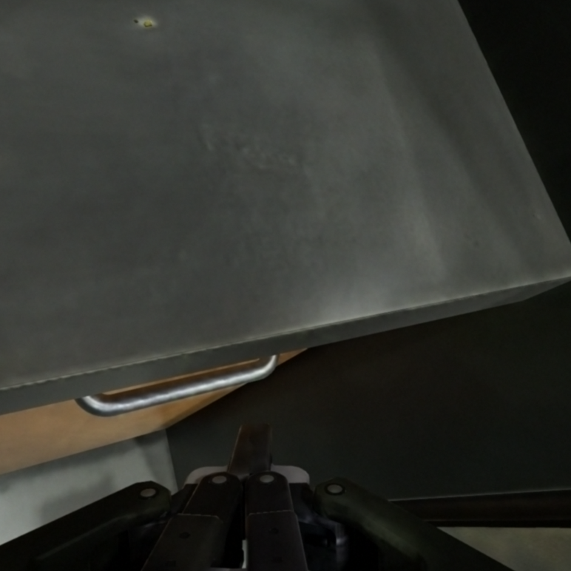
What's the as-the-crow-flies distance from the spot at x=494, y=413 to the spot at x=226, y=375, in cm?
~17.6 cm
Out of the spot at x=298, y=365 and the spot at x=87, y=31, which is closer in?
The spot at x=87, y=31
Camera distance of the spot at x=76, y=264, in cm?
~14.5 cm
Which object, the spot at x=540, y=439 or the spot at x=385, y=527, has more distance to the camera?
The spot at x=540, y=439
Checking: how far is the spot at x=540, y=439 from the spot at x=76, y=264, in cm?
~26.9 cm
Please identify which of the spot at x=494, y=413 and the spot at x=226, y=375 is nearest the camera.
The spot at x=226, y=375
